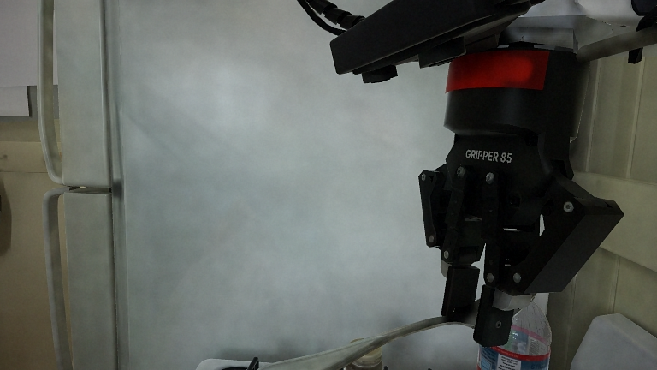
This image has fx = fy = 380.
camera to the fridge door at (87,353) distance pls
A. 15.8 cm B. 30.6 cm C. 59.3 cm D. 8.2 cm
C.
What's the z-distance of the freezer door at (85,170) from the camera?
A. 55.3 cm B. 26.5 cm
A.
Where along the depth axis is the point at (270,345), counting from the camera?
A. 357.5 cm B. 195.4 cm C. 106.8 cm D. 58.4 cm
D.
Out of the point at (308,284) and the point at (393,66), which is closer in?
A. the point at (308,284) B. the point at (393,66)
B.
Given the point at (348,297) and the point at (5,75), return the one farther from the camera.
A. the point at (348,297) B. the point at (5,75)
B.
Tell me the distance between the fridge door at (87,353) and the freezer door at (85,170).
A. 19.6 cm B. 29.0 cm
B.
